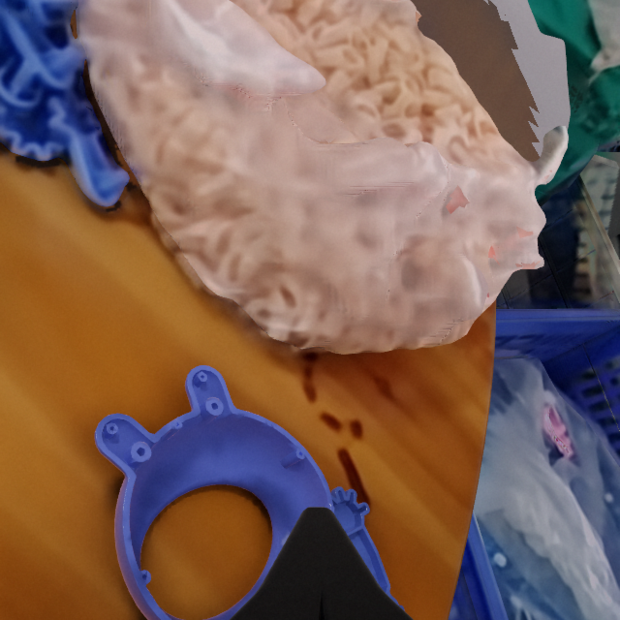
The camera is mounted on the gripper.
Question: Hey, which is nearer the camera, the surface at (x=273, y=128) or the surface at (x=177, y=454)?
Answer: surface at (x=177, y=454)

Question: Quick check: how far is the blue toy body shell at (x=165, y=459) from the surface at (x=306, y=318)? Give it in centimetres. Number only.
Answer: 6.7

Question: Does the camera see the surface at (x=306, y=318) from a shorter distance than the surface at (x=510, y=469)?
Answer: yep

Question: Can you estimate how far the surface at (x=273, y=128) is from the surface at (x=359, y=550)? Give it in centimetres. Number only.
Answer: 13.9

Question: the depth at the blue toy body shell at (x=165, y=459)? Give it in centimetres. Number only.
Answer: 18.7

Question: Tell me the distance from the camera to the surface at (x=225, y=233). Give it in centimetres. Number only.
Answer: 21.4

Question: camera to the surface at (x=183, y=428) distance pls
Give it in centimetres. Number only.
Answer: 18.5

